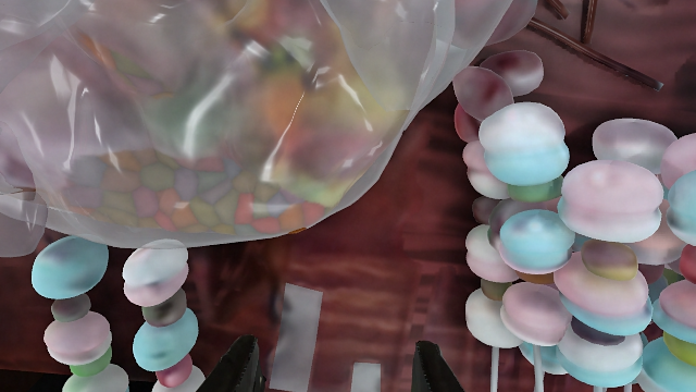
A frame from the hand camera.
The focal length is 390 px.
Q1. Tell which is farther away: the brown twist tie at <591, 10> or the spot at <613, 229>.
A1. The brown twist tie at <591, 10>.

Q2. Tell which is farther away: the spot at <145, 302> or the spot at <584, 172>.
A2. The spot at <145, 302>.

Q3. Tell which is farther away: the spot at <576, 210> or the spot at <534, 327>.
A3. The spot at <534, 327>.

Q4. If I'm looking through this camera, how far away is the spot at <60, 290>? No need to be exact.
A4. 7 inches.

Q5. The spot at <557, 316> — depth? No need to be exact.
A5. 6 inches.

